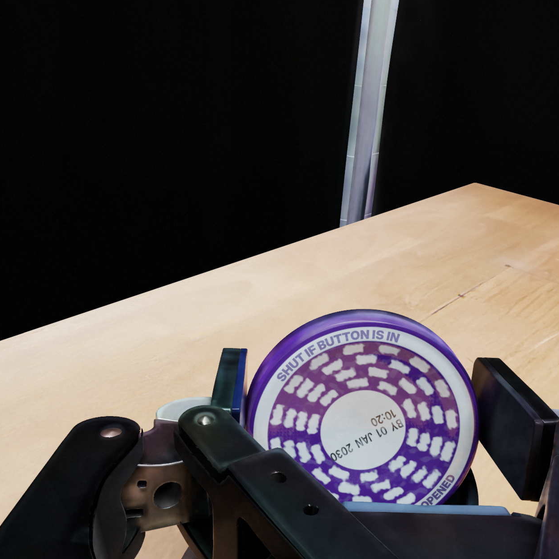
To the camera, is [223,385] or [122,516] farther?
[223,385]

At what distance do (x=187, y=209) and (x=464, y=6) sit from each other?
44.2 centimetres

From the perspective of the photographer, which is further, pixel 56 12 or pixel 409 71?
pixel 409 71

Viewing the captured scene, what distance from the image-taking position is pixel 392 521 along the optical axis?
9.5cm

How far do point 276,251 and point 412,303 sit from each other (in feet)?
0.420

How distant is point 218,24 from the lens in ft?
2.176

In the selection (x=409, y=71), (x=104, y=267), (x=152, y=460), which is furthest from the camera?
(x=409, y=71)

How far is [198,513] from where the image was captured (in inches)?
4.66

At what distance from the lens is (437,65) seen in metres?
0.756

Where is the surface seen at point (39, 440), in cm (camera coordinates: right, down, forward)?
(-11.1, 7.4, 25.8)

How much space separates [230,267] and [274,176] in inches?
15.55

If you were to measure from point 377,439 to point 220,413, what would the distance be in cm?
5.8

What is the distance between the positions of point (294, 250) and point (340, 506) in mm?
398

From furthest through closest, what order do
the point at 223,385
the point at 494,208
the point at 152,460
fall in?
the point at 494,208 → the point at 223,385 → the point at 152,460

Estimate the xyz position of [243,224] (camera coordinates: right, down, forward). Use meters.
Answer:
(-0.053, -0.081, 0.826)

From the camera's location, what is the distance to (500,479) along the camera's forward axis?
257mm

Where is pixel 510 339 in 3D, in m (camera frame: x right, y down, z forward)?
(0.153, 0.040, 0.371)

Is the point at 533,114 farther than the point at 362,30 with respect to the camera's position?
No

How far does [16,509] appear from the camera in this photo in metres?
0.088

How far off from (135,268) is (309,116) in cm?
32.9

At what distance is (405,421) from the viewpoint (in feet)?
0.516

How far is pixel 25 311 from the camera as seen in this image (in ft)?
2.109

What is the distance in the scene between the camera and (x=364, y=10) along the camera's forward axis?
5.401 ft
